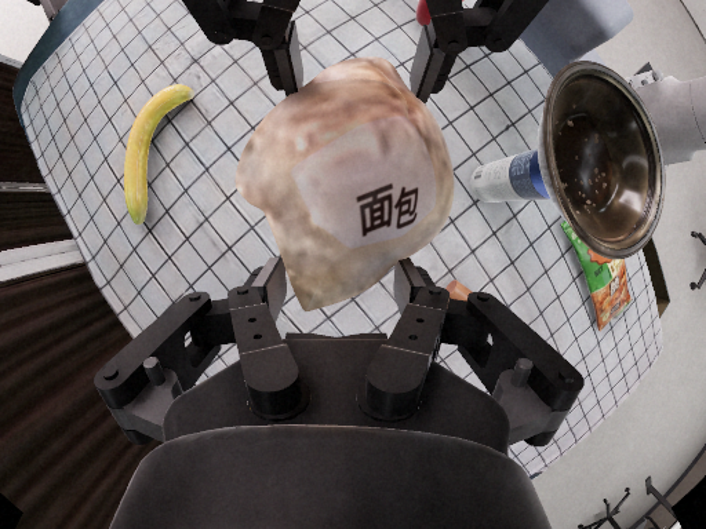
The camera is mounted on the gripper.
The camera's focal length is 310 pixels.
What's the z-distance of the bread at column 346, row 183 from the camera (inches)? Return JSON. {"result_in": 4.7}
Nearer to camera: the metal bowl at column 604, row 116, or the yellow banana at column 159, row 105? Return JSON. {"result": "metal bowl"}
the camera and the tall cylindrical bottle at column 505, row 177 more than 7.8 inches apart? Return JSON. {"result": true}
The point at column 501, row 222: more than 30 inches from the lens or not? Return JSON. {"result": false}
